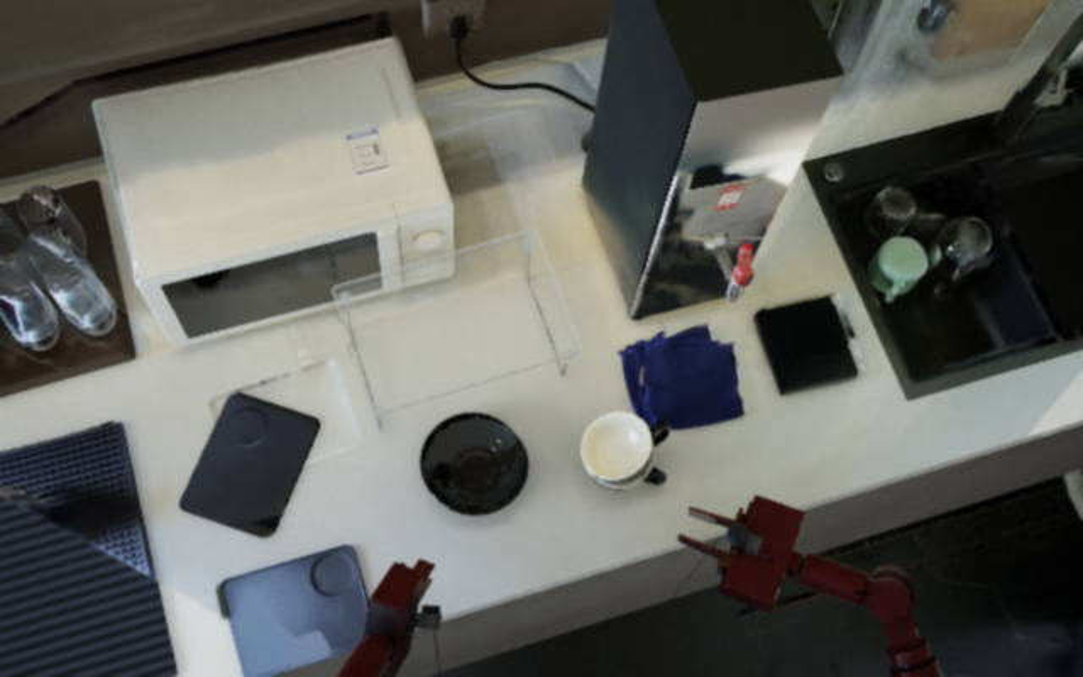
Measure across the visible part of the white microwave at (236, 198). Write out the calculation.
Real span ≈ 44.3 cm
Opposite edges: (121, 227), (434, 150)
Span in pixels = √((434 − 121)² + (227 − 150)²) = 322 px
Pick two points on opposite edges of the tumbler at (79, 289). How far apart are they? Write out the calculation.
Real span ≈ 6.5 cm
Opposite edges: (58, 304), (98, 277)
Span in pixels = √((98 − 58)² + (304 − 277)²) = 48 px
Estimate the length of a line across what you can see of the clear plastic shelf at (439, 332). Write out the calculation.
Real span ≈ 31.6 cm
Opposite edges: (353, 359), (561, 296)
Span in pixels = √((561 − 353)² + (359 − 296)²) = 217 px
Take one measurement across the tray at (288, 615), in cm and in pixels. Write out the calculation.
Real span ≈ 19.4 cm
Opposite edges: (231, 632), (366, 593)
Span in pixels = √((366 − 231)² + (632 − 593)²) = 141 px
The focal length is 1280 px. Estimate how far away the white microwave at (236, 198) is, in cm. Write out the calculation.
Distance from the camera = focal length × real span / span in pixels = 1280 × 44.3 / 322 = 176.1 cm
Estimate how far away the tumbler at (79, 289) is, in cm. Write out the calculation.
Distance from the camera = focal length × real span / span in pixels = 1280 × 6.5 / 48 = 173.3 cm
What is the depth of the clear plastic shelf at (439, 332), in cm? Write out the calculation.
Distance from the camera = focal length × real span / span in pixels = 1280 × 31.6 / 217 = 186.4 cm
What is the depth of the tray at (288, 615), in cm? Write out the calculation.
Distance from the camera = focal length × real span / span in pixels = 1280 × 19.4 / 141 = 176.1 cm
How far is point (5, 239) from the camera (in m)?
1.778
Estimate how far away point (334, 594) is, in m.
1.817
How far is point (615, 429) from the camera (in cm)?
188.3
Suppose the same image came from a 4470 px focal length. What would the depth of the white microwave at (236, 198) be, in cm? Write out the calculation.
Distance from the camera = focal length × real span / span in pixels = 4470 × 44.3 / 322 = 615.0 cm
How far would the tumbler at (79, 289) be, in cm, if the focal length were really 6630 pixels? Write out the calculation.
Distance from the camera = focal length × real span / span in pixels = 6630 × 6.5 / 48 = 897.8 cm
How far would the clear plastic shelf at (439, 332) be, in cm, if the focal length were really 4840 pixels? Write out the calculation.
Distance from the camera = focal length × real span / span in pixels = 4840 × 31.6 / 217 = 704.8 cm
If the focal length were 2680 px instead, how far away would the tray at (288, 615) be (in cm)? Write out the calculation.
Distance from the camera = focal length × real span / span in pixels = 2680 × 19.4 / 141 = 368.7 cm
